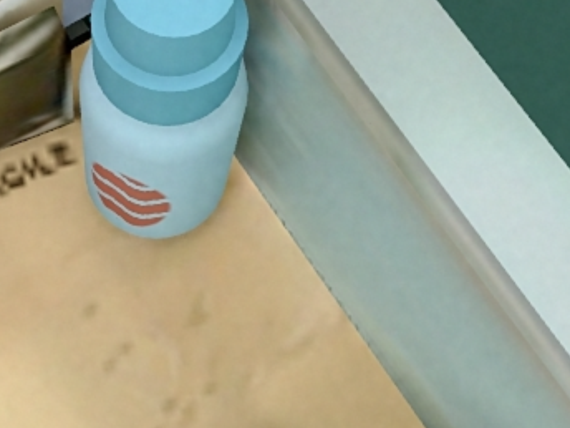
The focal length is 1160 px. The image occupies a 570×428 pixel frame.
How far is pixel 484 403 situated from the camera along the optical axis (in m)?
0.485

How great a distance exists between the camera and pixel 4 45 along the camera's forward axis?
47.8 cm

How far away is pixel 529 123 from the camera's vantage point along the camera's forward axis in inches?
15.70

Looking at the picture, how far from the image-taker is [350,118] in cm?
43.8

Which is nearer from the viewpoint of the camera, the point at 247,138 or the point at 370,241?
the point at 370,241

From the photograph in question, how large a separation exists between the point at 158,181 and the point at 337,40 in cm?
12.1

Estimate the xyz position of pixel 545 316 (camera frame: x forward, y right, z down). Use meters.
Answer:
(0.381, 0.082, 0.032)

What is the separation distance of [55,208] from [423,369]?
0.626 ft

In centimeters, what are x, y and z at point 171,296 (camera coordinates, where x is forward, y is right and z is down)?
(56.4, -5.5, 4.0)

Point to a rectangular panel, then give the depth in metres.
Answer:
(20, 67), 0.484 metres

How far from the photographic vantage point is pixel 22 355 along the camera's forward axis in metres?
0.545

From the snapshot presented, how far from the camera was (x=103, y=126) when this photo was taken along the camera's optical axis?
0.457m

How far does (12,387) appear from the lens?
54.0 cm

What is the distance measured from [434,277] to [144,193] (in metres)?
0.129

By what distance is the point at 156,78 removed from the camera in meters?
0.411

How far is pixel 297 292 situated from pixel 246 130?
84 mm
